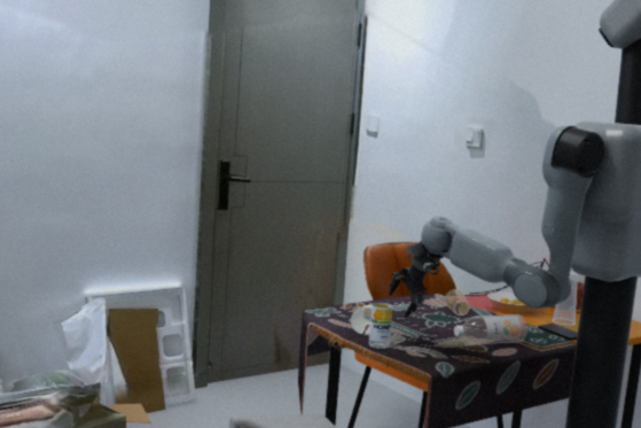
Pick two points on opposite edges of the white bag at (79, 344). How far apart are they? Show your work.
True size ≈ 17.7 cm
Edges: (60, 345), (106, 343)
Apparent size = √((106 − 60)² + (345 − 343)²) = 46 px
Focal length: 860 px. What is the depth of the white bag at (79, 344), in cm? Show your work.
Depth = focal length × true size / apparent size = 860 × 17.7 / 46 = 330.9 cm
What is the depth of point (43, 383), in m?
3.200
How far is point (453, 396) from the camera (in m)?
2.322
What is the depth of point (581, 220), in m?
2.155
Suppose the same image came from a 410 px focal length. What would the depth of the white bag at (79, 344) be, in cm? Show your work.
Depth = focal length × true size / apparent size = 410 × 17.7 / 46 = 157.8 cm
